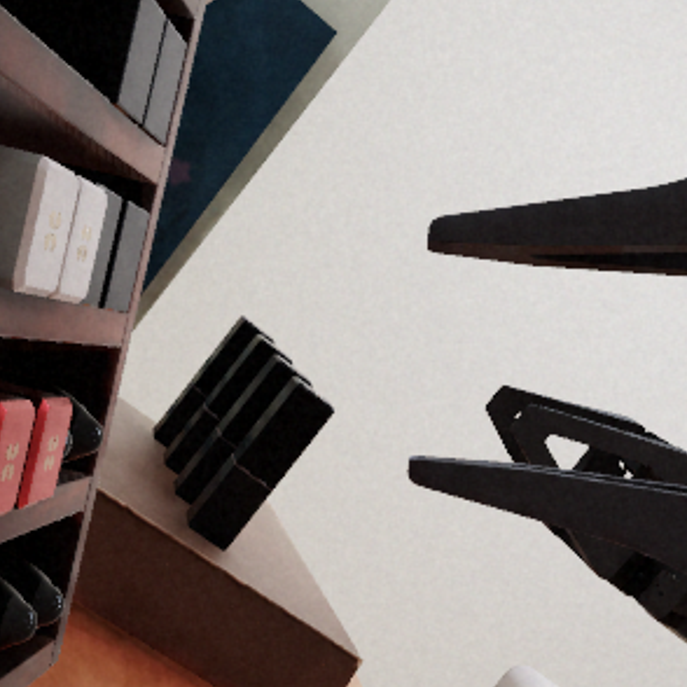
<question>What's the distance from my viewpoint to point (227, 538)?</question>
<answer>59.9 cm</answer>
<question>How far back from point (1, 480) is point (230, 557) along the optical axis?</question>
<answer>37.1 cm</answer>
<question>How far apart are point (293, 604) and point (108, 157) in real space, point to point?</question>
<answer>35.5 cm</answer>
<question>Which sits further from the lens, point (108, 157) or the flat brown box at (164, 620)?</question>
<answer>the flat brown box at (164, 620)</answer>
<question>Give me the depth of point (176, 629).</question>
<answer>56.9 cm</answer>
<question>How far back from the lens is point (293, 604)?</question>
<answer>60.2 cm</answer>
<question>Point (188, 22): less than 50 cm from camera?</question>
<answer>yes</answer>
